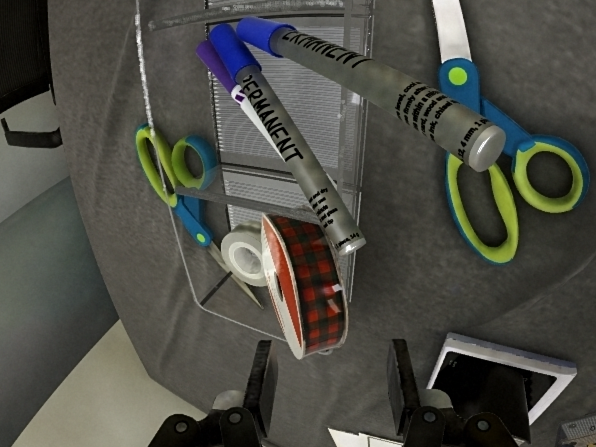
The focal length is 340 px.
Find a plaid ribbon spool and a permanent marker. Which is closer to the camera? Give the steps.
Plaid ribbon spool: pixel (314, 262), depth ≈ 17.8 cm
Permanent marker: pixel (279, 121), depth ≈ 15.4 cm
Compare the depths: 15.4 < 17.8
Answer: permanent marker
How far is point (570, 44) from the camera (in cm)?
11.2
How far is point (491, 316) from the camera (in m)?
0.229
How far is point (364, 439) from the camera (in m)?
0.441
